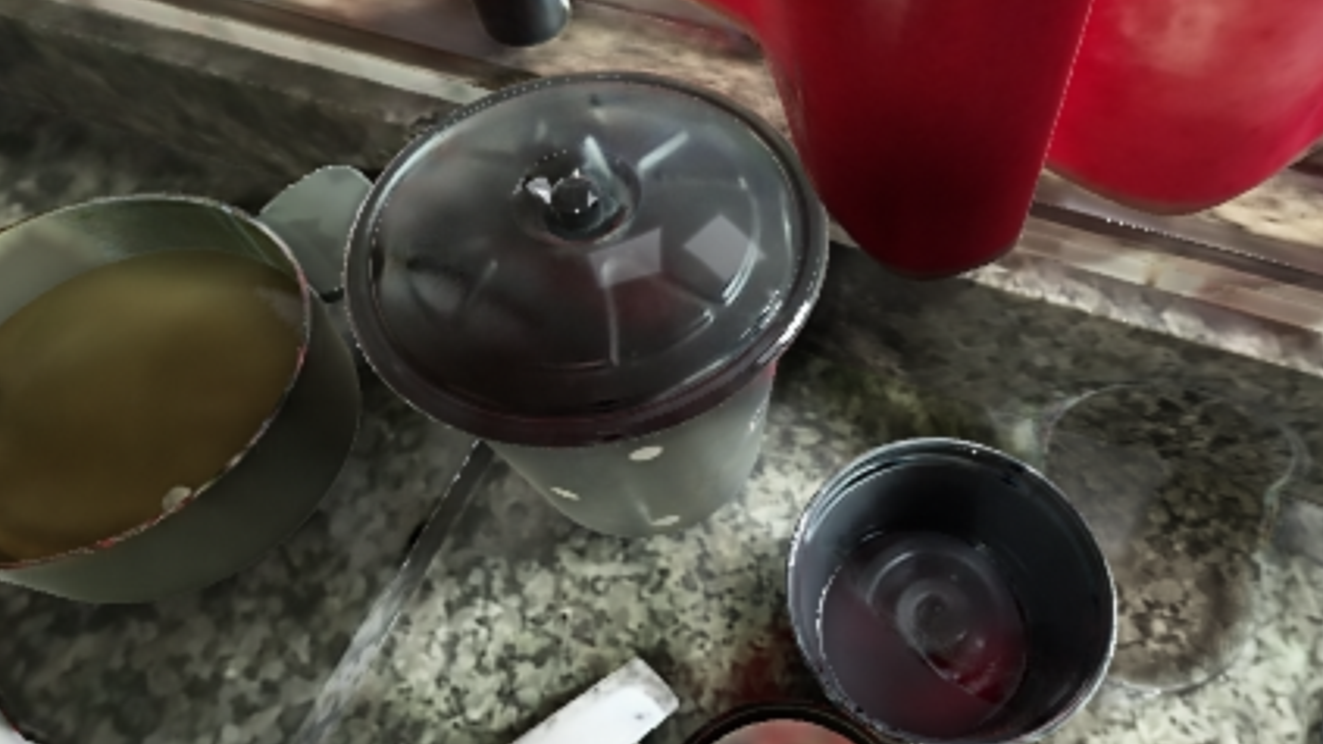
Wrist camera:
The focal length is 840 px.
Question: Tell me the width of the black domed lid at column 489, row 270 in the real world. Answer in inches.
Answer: I'd estimate 7in.

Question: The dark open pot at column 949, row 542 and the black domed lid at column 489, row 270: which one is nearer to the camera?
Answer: The black domed lid, it seems.

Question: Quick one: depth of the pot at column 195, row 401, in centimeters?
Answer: Estimated at 41cm.

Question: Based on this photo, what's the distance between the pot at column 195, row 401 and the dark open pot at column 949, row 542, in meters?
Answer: Close to 0.38m.

